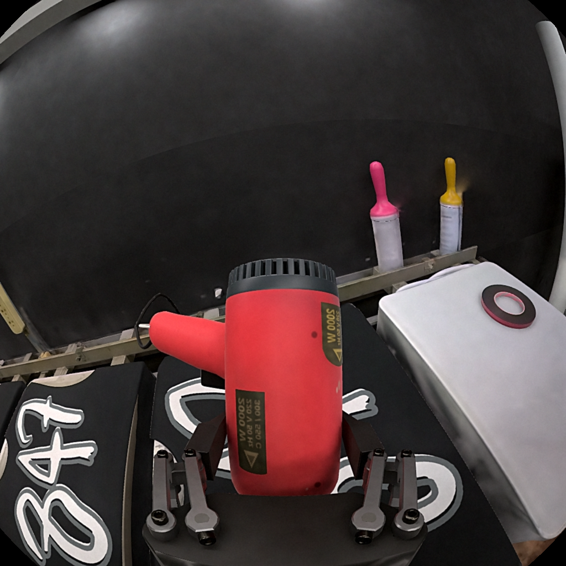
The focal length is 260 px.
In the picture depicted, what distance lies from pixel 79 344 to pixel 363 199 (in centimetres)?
85.1

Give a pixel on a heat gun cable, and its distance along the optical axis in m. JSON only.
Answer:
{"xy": [136, 331], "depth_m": 0.280}

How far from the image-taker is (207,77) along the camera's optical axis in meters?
0.370

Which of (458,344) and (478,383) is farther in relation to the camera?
(458,344)

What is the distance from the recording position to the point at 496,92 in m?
0.466

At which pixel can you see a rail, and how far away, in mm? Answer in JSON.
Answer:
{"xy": [372, 284], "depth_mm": 575}

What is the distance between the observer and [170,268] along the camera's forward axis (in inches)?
21.89

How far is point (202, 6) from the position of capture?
0.277 m

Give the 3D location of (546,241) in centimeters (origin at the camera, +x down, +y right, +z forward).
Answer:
(-24.3, 153.5, 92.2)

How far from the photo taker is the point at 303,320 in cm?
13.2

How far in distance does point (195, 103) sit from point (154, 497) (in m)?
0.551

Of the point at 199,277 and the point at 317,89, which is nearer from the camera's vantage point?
the point at 317,89

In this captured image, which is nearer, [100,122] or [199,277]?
[100,122]

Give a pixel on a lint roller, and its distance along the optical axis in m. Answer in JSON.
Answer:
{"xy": [452, 243], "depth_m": 0.608}

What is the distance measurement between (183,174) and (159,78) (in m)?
0.215

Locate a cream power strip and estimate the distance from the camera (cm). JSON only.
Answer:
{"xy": [14, 325], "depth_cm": 42.6}

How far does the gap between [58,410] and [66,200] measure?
0.453 metres

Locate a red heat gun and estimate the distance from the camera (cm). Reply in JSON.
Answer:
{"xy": [252, 355], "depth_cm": 12.9}

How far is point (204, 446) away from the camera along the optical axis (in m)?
0.106

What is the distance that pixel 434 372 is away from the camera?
34.5 cm

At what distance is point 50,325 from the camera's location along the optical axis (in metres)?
0.533

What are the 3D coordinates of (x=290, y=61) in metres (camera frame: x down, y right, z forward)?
(-0.445, 0.015, 0.385)
